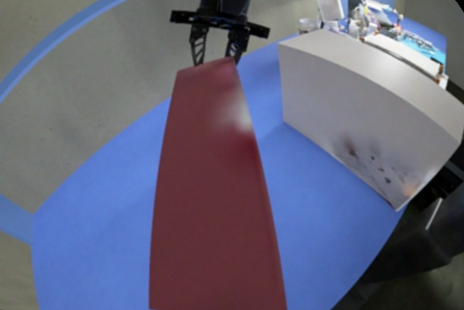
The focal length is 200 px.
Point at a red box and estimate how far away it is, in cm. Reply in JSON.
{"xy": [208, 106], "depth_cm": 20.2}
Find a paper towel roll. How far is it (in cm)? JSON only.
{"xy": [327, 8], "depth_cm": 38.5}
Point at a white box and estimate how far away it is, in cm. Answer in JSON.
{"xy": [336, 105], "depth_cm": 25.2}
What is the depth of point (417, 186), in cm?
18.0
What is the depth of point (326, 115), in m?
0.285
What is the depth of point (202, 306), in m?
0.102
